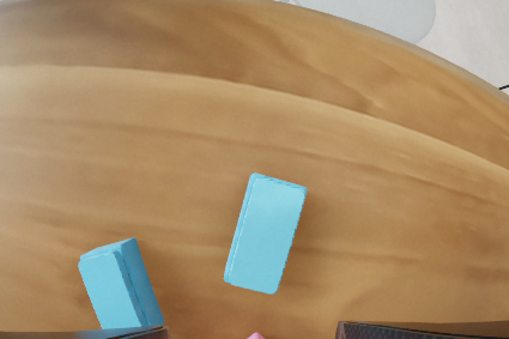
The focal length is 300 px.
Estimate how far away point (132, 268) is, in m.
0.11
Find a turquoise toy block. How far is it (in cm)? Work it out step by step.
Position in the image: (252, 244)
Edges: (249, 289), (279, 179)
Apparent size = sqrt((279 - 249)^2 + (289 - 179)^2) = 114 px
Actual size: about 3.9 cm
Depth = focal length * actual size / apparent size = 300 * 3.9 / 114 = 10.3 cm
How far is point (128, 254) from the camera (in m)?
0.11
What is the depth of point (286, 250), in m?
0.10
